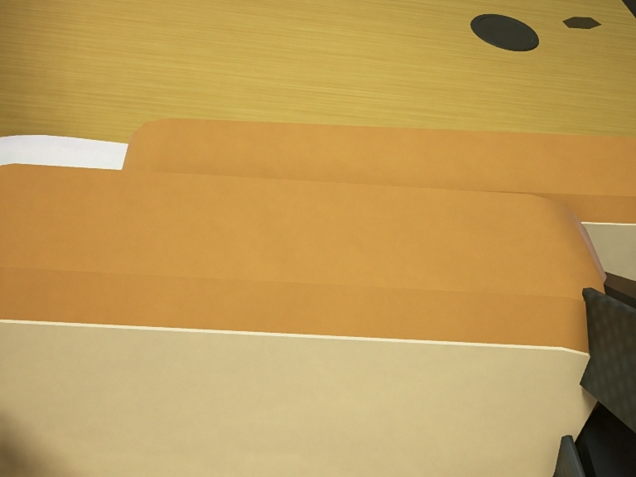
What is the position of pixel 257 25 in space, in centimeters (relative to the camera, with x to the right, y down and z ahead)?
(-4.6, -16.3, 53.9)

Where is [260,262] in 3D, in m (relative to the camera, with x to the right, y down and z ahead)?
(-0.005, 0.002, 0.060)

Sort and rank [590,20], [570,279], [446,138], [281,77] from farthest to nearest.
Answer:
[590,20] → [281,77] → [446,138] → [570,279]

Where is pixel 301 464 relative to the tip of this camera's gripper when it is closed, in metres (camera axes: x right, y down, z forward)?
(0.003, 0.012, -0.007)

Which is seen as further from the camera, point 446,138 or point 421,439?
point 446,138

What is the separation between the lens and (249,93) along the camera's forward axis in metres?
0.474

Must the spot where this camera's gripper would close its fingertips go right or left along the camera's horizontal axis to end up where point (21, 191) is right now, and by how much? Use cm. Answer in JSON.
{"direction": "left", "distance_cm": 2.2}

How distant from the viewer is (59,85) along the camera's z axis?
1.458ft

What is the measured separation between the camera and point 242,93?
0.471m

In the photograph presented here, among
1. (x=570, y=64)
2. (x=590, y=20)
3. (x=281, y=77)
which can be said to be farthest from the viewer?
(x=590, y=20)

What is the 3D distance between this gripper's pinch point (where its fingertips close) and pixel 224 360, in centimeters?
1.8

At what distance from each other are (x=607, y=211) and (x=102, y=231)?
0.079 m

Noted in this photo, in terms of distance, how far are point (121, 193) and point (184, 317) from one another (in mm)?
15

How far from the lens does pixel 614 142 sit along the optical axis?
117 mm

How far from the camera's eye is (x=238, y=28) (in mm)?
531

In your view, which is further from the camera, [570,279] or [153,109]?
[153,109]

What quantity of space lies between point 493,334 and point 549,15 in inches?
25.44

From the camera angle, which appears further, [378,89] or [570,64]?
[570,64]

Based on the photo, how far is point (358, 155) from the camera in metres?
0.111

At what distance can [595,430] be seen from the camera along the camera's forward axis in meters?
0.068

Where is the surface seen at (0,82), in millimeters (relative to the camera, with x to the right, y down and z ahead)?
(-196, -96, 437)

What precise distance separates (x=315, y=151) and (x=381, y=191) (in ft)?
0.142

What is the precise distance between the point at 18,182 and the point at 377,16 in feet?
1.805

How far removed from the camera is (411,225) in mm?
65

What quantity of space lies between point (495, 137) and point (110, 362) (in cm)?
7.7

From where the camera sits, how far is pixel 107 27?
501mm

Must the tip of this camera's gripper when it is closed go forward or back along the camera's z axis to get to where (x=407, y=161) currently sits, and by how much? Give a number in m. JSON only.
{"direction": "forward", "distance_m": 0.032}
